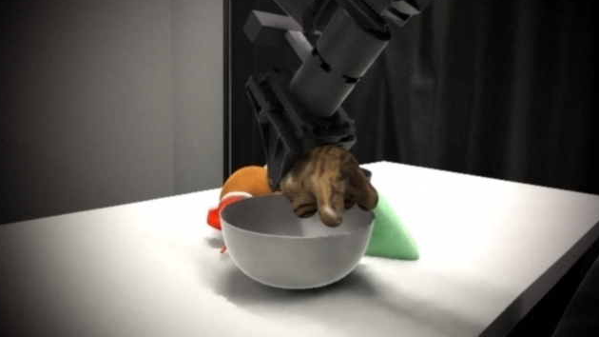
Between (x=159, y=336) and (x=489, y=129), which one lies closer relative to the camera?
(x=159, y=336)

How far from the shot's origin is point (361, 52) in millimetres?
393

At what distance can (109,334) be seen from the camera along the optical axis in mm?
367

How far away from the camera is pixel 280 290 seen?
1.467 feet

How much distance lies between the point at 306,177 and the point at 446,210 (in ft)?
1.341

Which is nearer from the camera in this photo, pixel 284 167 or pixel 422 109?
pixel 284 167

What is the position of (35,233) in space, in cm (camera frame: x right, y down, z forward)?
(-35.7, 8.8, 60.6)

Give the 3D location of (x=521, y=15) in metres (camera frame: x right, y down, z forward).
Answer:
(0.623, -0.428, 1.167)

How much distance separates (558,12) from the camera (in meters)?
1.094

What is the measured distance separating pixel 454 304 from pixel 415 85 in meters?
1.101

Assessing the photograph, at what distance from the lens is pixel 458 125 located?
133.4cm

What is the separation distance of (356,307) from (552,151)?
0.970 m

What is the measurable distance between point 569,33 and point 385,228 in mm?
903

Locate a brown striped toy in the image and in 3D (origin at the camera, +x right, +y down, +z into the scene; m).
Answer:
(319,182), at (0.021, 0.013, 0.426)

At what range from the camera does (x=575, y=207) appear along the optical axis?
80.0cm

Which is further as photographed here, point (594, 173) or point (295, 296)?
point (594, 173)

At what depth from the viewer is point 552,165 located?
44.62 inches

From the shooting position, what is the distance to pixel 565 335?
26.5 centimetres
